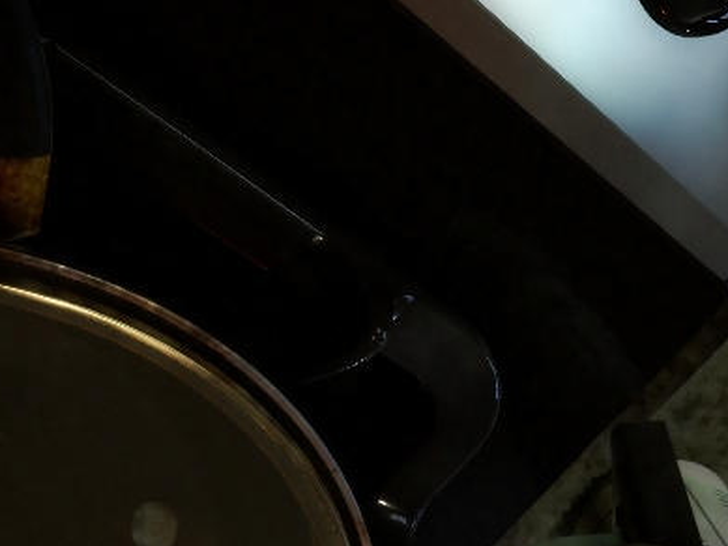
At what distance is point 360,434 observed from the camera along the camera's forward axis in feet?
1.26

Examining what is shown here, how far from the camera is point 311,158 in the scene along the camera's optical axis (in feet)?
1.13

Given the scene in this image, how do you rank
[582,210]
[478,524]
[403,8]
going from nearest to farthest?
[403,8] → [582,210] → [478,524]

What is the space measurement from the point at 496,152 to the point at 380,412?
82 millimetres

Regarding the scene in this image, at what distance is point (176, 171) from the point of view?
312mm

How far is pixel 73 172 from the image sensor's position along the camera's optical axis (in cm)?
33.5

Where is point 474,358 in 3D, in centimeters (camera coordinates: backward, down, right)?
(-35.0, 2.2, 2.9)

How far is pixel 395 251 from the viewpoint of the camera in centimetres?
36.1

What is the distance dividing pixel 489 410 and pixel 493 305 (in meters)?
0.03

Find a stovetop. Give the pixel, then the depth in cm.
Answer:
(362, 285), 31.9 cm

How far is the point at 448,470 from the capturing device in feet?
1.19

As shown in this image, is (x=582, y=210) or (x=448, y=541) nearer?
(x=582, y=210)

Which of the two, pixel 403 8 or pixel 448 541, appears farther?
pixel 448 541

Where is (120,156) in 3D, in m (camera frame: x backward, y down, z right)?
(-0.308, -0.026, -0.053)

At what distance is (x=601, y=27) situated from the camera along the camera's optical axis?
350 mm

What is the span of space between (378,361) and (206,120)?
84 millimetres

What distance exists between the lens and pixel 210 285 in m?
0.35

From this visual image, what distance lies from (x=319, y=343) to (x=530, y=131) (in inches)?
3.36
